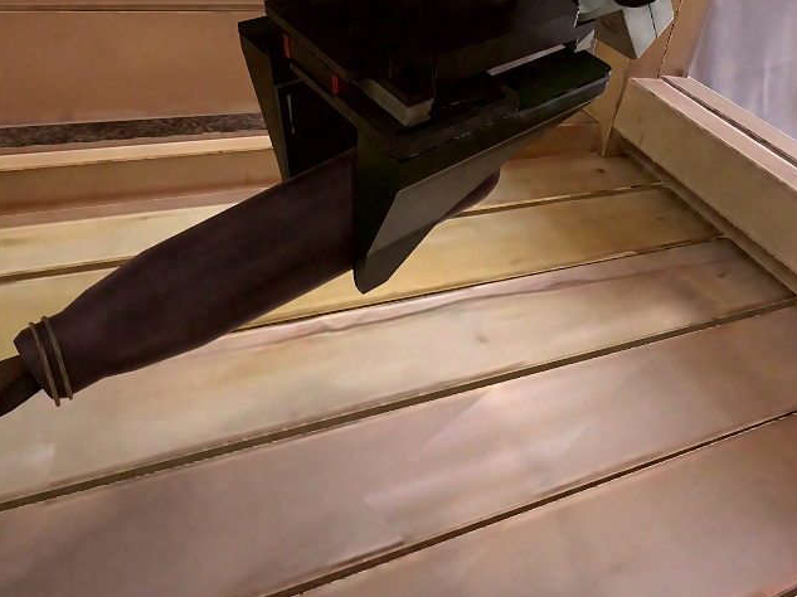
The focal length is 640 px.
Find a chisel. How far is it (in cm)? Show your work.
Location: (288, 227)
Edge pixels: (157, 243), (207, 343)
Size in the image = sqrt((207 - 157)**2 + (343 - 243)**2) = 112 px
True size ~ 3.7 cm
Distance from the camera = focal length * true size / size in the image = 640 * 3.7 / 112 = 21.1 cm
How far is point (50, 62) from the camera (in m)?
0.73
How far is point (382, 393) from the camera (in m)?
0.34
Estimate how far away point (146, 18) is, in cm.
74.1
